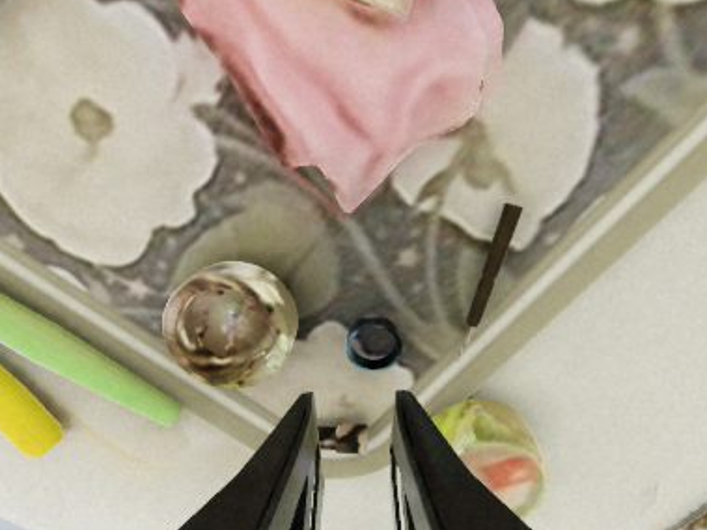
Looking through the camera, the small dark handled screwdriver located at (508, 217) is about 0.125 m away.
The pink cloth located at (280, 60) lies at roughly 0.109 m from the camera.
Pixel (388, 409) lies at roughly 0.159 m from the camera.
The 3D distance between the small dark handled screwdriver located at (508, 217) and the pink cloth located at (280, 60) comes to 0.090 m.
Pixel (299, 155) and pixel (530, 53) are 0.082 m apart.
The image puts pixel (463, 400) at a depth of 0.157 m.
